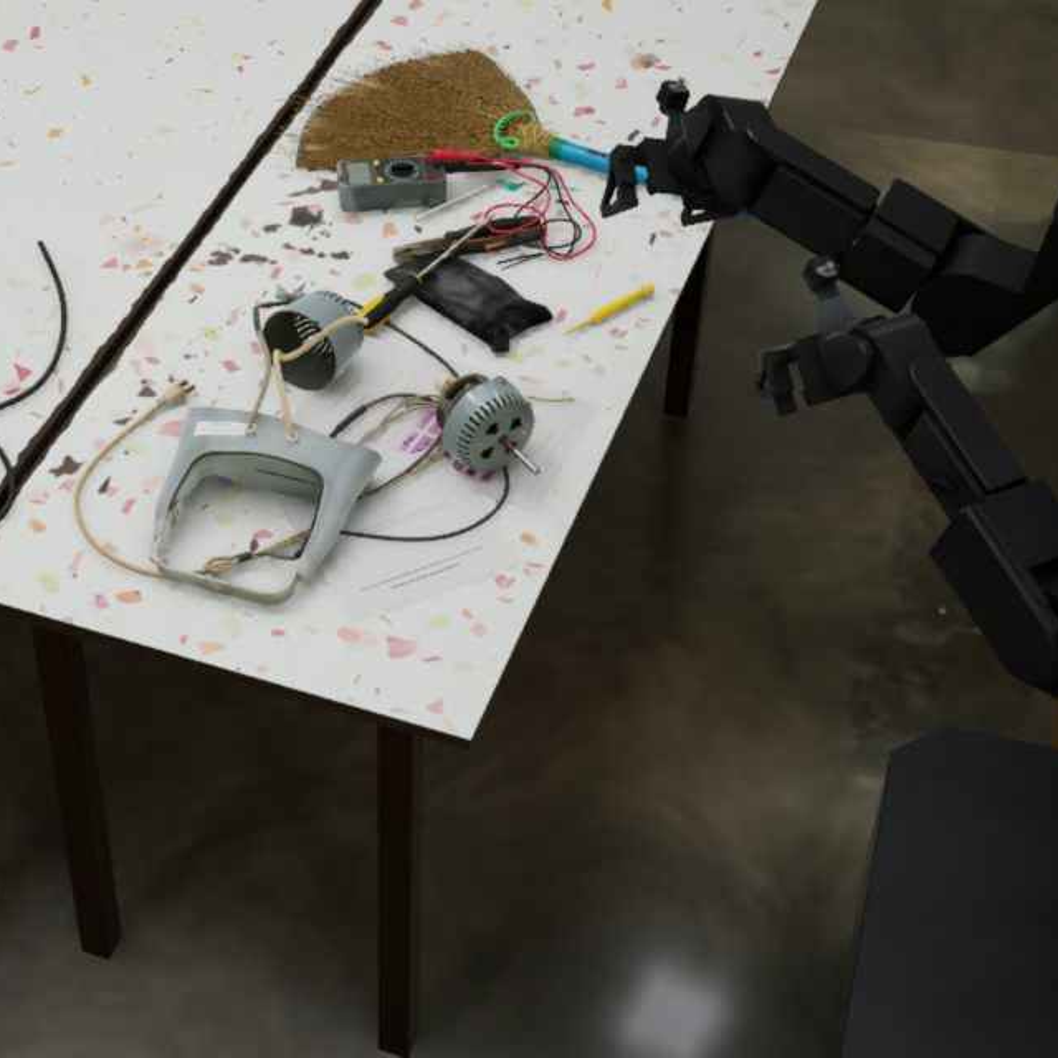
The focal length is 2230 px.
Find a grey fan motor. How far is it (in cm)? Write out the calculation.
Pixel: (490, 430)
Opposite edges: (438, 424), (533, 424)
Apparent span = 533 - 438 = 95 px
Actual span ≈ 10.7 cm
Distance = focal length · actual span / apparent span = 2230 · 10.7 / 95 = 251.2 cm
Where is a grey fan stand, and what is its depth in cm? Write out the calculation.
Pixel: (309, 462)
Opposite edges: (165, 479), (337, 535)
Apparent span = √((337 - 165)² + (535 - 479)²) = 181 px
Actual span ≈ 19.4 cm
Distance = focal length · actual span / apparent span = 2230 · 19.4 / 181 = 239.0 cm
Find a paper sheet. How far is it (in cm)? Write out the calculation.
Pixel: (367, 576)
Opposite edges: (329, 583), (497, 526)
Apparent span = √((497 - 329)² + (583 - 526)²) = 177 px
Actual span ≈ 19.5 cm
Distance = focal length · actual span / apparent span = 2230 · 19.5 / 177 = 245.7 cm
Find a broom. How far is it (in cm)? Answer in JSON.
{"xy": [372, 119], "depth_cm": 289.6}
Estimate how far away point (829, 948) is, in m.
2.841
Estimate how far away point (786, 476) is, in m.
3.490
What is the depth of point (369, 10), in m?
3.162
